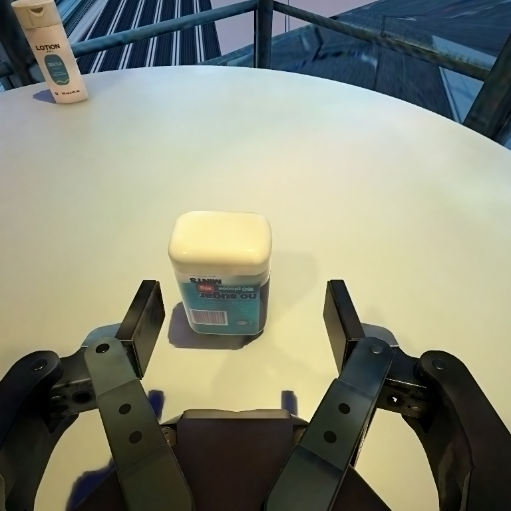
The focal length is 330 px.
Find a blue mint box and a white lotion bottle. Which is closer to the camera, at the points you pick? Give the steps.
Blue mint box: pixel (213, 295), depth ≈ 20.3 cm
White lotion bottle: pixel (50, 56), depth ≈ 42.6 cm
Depths: 20.3 < 42.6
Answer: blue mint box
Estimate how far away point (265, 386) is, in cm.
22.5
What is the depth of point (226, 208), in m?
0.339
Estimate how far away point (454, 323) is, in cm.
25.9
